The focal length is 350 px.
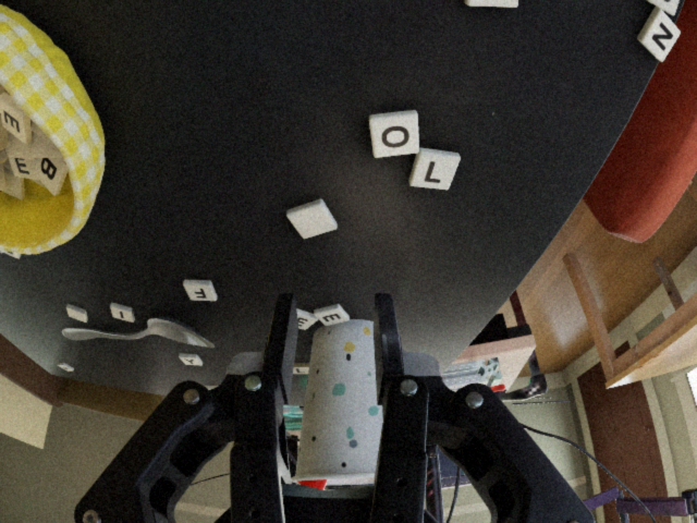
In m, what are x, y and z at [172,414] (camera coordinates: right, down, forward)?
(-0.050, 0.043, 0.085)

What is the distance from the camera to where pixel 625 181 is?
20.95 inches

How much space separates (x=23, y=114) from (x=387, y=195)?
0.163 metres

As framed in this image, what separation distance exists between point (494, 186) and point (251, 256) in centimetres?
13.4

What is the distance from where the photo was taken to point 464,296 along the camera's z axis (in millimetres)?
235

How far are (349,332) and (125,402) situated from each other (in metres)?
1.831

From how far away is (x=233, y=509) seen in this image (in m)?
0.063

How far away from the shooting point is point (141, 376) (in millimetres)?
356

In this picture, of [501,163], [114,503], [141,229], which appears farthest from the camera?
[141,229]

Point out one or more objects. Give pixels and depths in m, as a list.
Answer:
- silver spoon (170,326): 0.252 m
- blank white tile (322,222): 0.168 m

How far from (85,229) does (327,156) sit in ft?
0.489

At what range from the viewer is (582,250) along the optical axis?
1612 millimetres

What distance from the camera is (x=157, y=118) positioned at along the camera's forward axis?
122 millimetres

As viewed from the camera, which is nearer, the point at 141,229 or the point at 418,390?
the point at 418,390

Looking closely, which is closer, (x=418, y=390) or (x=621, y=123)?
(x=418, y=390)

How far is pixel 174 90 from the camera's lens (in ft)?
0.373

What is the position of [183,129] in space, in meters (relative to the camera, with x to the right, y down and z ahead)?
(-0.068, -0.054, 0.128)

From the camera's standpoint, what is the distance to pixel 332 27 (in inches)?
3.98
